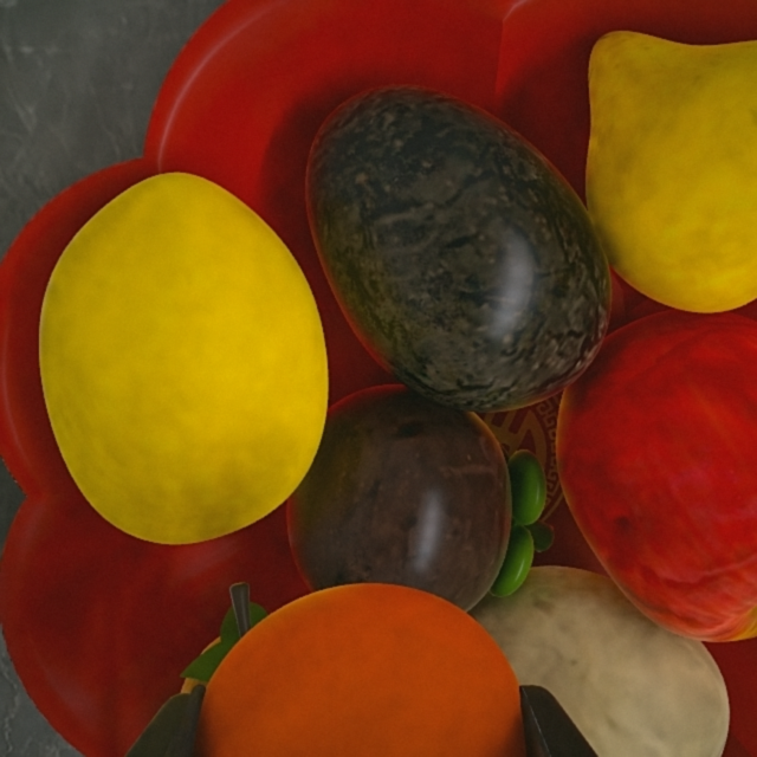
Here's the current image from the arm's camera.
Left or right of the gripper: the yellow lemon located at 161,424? Left.
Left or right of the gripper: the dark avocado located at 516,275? Right.
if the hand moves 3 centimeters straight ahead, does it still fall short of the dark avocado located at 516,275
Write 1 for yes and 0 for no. 1
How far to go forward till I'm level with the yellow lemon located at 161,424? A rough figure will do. Approx. 5 centimeters.
